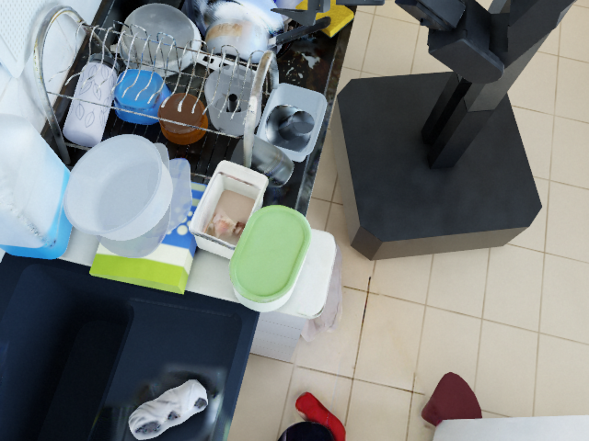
[INFO] range to the white cloth at (x=184, y=398): 0.93 m.
[INFO] the dish drying rack at (x=257, y=86) range from camera: 0.89 m.
[INFO] depth order pixel (x=381, y=18) vs the clear plastic lid at (x=143, y=242) - farther: Pixel (x=381, y=18).
